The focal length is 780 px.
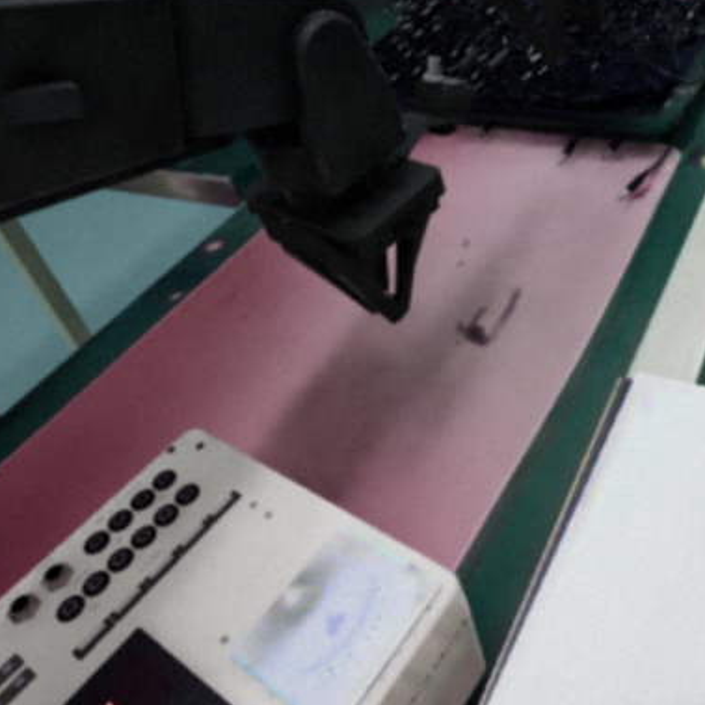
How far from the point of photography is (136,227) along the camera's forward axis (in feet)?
7.54

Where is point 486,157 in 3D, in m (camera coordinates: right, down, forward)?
(0.121, -0.178, 0.678)

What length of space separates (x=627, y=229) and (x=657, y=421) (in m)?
0.24

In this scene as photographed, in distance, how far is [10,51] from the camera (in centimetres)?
24.4

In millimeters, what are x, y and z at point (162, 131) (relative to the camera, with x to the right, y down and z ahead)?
(-71, -86, 304)

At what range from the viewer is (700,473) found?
32.0 cm

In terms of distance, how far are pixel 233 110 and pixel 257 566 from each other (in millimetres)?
191

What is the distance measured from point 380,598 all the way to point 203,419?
246 millimetres

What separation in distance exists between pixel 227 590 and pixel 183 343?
28.4cm

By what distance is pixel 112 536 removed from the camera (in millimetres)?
388

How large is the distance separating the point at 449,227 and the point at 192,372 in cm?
22.0

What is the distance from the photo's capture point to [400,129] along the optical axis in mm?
387

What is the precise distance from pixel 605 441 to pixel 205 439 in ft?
0.65

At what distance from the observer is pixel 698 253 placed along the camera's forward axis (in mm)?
505

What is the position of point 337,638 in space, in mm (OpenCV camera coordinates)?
(-3, 104, 312)

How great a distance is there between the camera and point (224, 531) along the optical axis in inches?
14.57

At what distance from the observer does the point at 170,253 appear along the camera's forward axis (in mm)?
2140

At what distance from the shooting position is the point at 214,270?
0.67 m
